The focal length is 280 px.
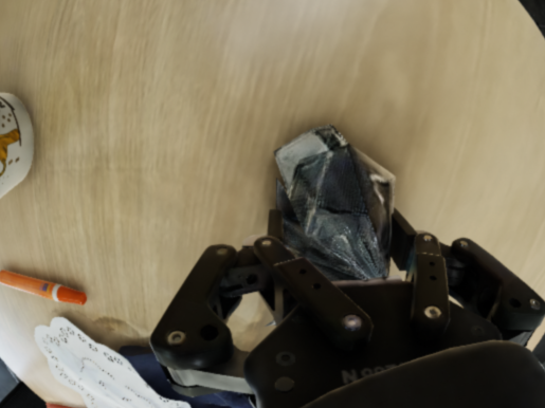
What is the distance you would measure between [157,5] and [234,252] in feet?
0.47

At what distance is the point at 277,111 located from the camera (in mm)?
149

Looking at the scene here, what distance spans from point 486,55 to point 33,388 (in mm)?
777

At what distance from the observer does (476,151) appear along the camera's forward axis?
6.00 inches

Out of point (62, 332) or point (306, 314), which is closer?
point (306, 314)

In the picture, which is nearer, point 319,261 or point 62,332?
point 319,261

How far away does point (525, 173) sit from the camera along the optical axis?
0.510ft

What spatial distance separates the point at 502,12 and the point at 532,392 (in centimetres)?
21.8

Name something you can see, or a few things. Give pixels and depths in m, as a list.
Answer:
- white paper doily (106, 396): 0.245 m
- orange marker (3, 278): 0.185 m

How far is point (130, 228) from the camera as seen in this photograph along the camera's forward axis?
0.582 feet

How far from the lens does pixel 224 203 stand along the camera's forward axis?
0.17 m

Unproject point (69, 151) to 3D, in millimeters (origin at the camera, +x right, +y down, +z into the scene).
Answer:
(-139, -38, 156)

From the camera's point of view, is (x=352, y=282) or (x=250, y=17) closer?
(x=352, y=282)

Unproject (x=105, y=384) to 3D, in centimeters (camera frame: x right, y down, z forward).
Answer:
(-19.7, 20.5, 23.7)

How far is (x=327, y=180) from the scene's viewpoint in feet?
0.43

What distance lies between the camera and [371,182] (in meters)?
0.13

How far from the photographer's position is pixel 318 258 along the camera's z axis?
0.518 feet

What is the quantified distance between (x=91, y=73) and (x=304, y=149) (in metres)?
0.14
